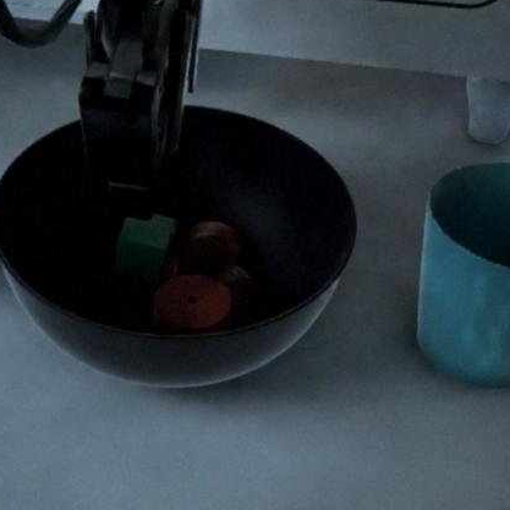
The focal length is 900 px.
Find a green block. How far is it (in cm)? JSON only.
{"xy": [152, 241], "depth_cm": 45.3}
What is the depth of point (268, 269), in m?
0.47
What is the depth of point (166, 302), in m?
0.44
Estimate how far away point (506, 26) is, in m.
0.49
